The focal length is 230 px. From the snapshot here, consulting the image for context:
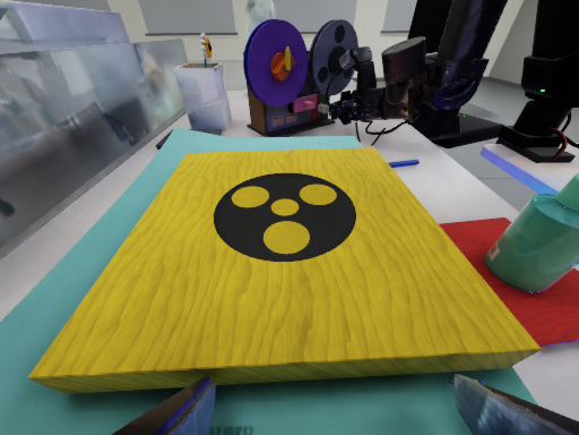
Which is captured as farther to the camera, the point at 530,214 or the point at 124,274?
the point at 530,214

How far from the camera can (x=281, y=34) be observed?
1.243ft

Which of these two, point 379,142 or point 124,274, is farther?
point 379,142

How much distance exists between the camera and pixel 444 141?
1.24m

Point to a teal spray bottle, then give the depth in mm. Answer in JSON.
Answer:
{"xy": [523, 245], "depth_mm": 178}

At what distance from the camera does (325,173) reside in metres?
0.14

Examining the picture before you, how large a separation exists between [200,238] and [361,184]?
0.296 feet

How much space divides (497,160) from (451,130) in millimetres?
670

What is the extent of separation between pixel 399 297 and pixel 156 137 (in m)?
0.58

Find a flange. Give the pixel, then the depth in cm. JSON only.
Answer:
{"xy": [278, 93], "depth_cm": 43.1}

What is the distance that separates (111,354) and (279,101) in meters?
0.46

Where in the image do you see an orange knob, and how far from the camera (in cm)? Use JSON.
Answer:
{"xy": [279, 59], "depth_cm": 39.6}

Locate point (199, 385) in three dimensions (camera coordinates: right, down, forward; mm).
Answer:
(-22, 41, 55)

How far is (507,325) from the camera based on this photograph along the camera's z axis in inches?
2.68

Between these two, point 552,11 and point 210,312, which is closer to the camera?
point 210,312

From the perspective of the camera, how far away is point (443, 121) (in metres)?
0.94

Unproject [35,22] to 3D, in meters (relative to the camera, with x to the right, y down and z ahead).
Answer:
(-0.408, -0.314, 0.364)

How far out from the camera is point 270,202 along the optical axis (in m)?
0.12

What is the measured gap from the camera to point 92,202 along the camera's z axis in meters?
0.32

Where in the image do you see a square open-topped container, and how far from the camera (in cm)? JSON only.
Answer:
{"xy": [212, 102], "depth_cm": 49.1}

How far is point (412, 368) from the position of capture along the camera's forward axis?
0.07 metres
